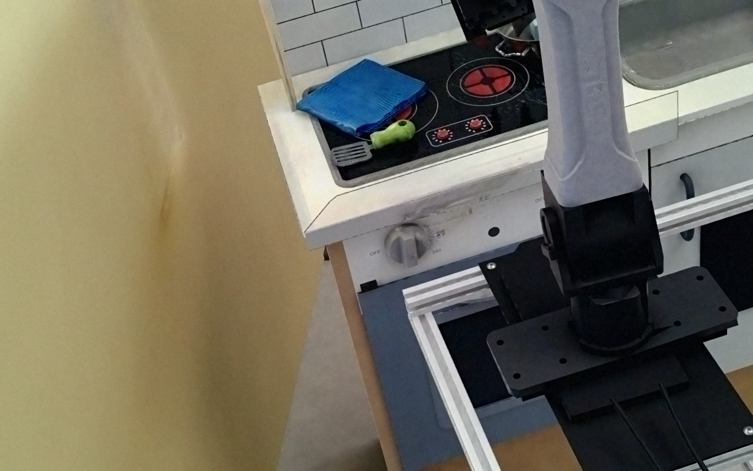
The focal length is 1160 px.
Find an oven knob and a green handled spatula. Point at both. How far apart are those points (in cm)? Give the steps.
Oven knob: at (410, 246), depth ≈ 118.5 cm
Green handled spatula: at (395, 130), depth ≈ 121.2 cm
Gap across the image ≈ 12.2 cm
Depth gap = 121.2 − 118.5 = 2.7 cm
Distance = √(gap across the image² + depth gap²) = √(12.2² + 2.7²) = 12.5 cm
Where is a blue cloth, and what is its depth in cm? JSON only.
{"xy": [373, 85], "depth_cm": 130.2}
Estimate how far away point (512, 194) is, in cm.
120.6
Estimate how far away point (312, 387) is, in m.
1.916
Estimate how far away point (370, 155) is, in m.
1.215
